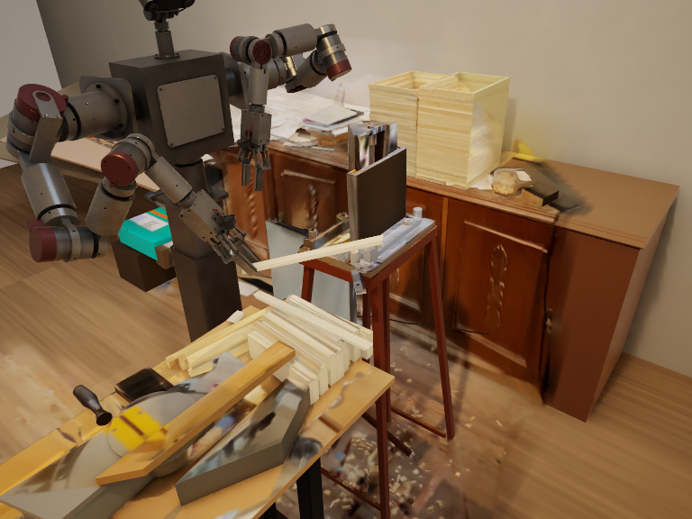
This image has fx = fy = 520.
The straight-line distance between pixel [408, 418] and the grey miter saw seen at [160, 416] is 128.8 cm.
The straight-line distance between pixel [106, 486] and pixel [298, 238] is 163.4 cm.
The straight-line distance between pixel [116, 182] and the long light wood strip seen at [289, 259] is 39.3 cm.
